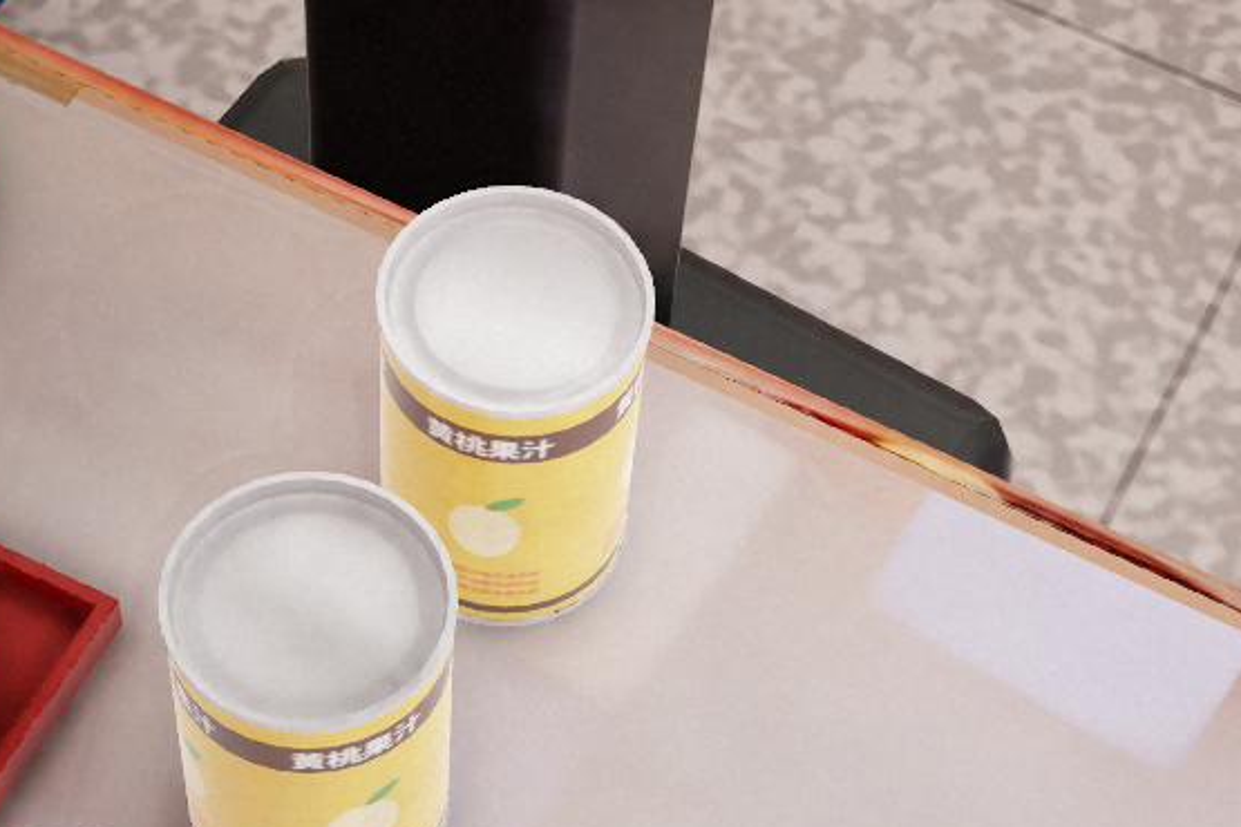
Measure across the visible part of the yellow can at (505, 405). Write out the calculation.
Real span ≈ 5.9 cm
Opposite edges: (380, 405), (639, 405)
Apparent span = 639 − 380 = 259 px
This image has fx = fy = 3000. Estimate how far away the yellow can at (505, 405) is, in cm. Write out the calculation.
Distance from the camera = focal length × real span ÷ apparent span = 3000 × 5.9 ÷ 259 = 68.3 cm
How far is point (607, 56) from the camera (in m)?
1.453
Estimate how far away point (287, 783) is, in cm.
62.8
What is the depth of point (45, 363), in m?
0.754
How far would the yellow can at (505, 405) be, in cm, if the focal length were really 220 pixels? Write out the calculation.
Distance from the camera = focal length × real span ÷ apparent span = 220 × 5.9 ÷ 259 = 5.0 cm
